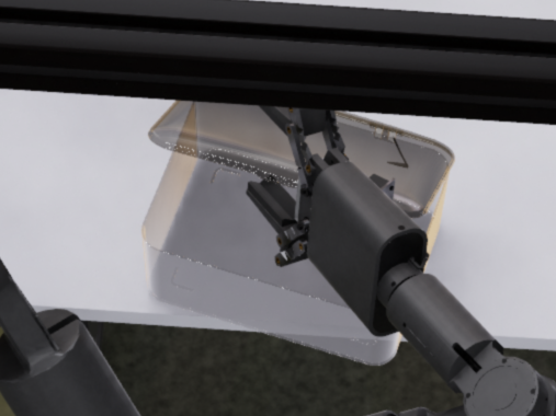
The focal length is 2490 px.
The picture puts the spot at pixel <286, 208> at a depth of 2.0 m.
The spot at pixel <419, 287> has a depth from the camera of 1.8 m.
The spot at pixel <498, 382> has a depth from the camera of 1.7 m.
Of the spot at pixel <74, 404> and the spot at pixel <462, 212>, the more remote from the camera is the spot at pixel <462, 212>.
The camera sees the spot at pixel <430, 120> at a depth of 2.2 m.
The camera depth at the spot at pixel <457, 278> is 2.2 m.
